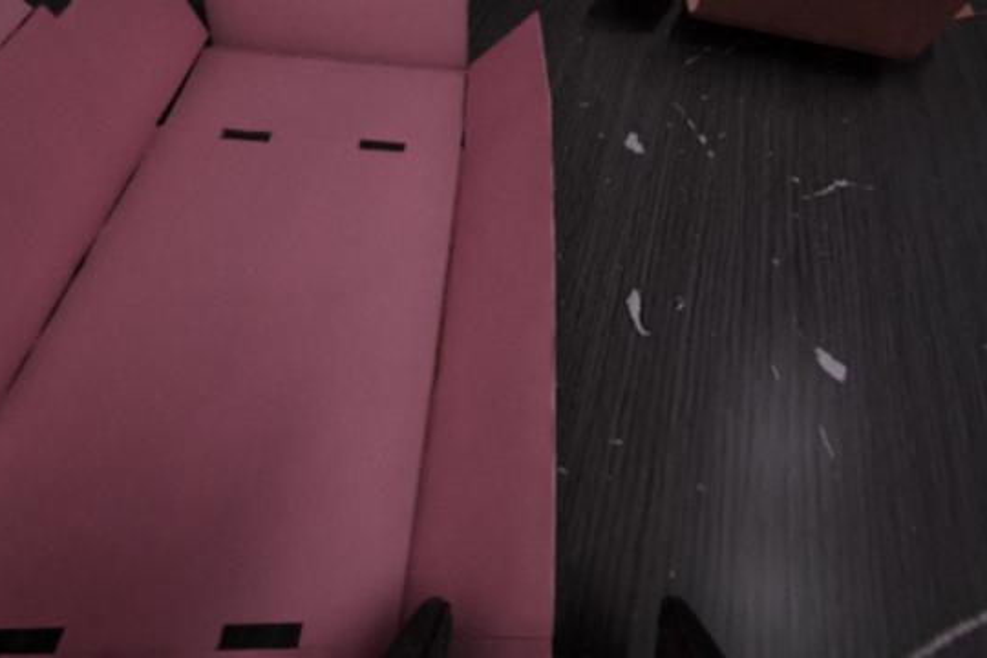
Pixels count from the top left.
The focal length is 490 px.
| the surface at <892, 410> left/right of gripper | right |
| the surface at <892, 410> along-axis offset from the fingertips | 5.9 centimeters |
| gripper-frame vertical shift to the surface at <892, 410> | 1.1 centimeters up |
